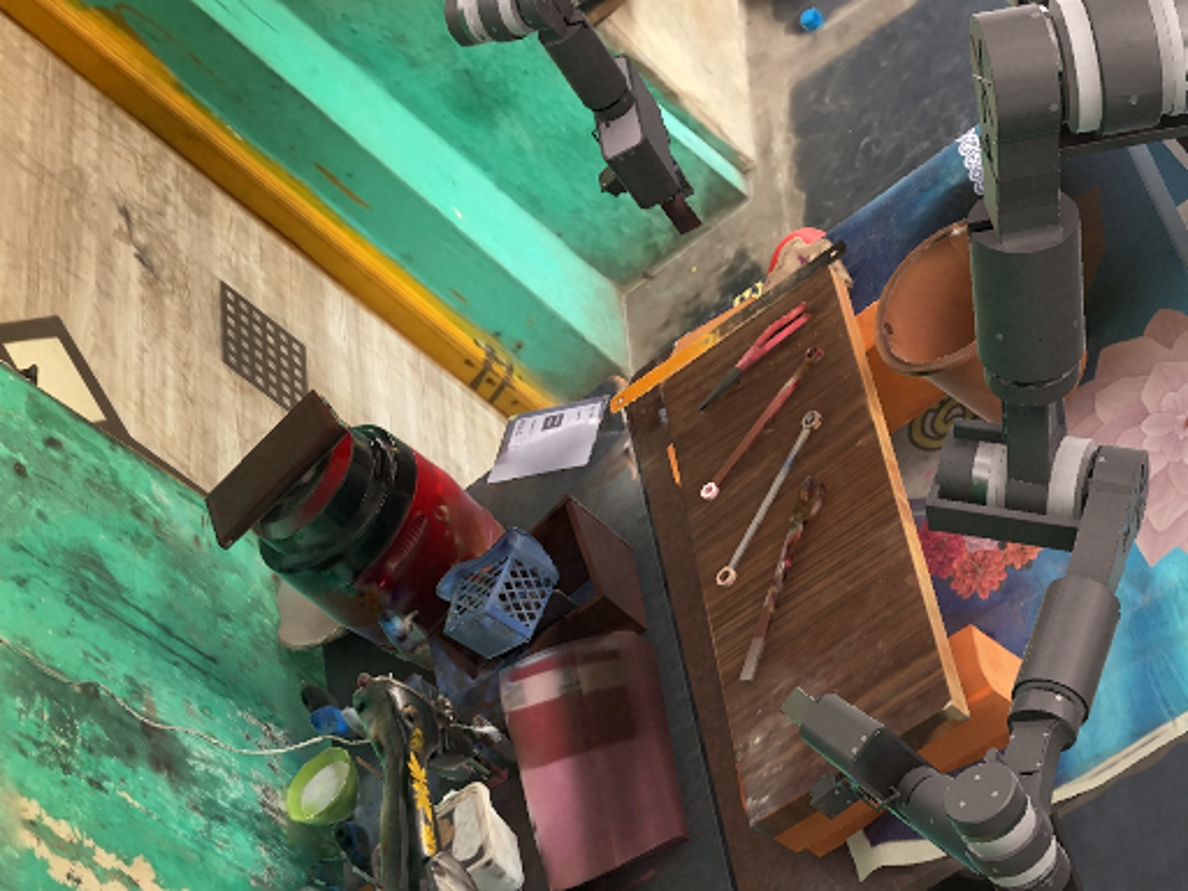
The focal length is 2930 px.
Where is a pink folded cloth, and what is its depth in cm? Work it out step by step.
Location: (574, 785)
Endpoints: (522, 777), (670, 740)
Size in the image = √((670 − 522)² + (777 − 740)²) = 153 px
Real size ≈ 15.3 cm
Depth = focal length × real size / size in the image = 2930 × 15.3 / 153 = 293.0 cm
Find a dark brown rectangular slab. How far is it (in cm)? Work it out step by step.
Location: (240, 513)
Endpoints: (213, 527), (332, 408)
Size in the image = √((332 − 213)² + (527 − 408)²) = 168 px
Real size ≈ 18.2 cm
Depth = focal length × real size / size in the image = 2930 × 18.2 / 168 = 317.4 cm
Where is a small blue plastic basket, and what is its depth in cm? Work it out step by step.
Location: (502, 639)
Endpoints: (445, 635), (552, 562)
Size in the image = √((552 − 445)² + (635 − 562)²) = 130 px
Real size ≈ 13.7 cm
Depth = focal length × real size / size in the image = 2930 × 13.7 / 130 = 308.8 cm
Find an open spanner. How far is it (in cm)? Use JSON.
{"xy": [799, 509], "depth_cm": 268.6}
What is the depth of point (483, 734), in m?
2.94
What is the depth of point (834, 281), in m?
2.85
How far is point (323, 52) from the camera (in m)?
4.31
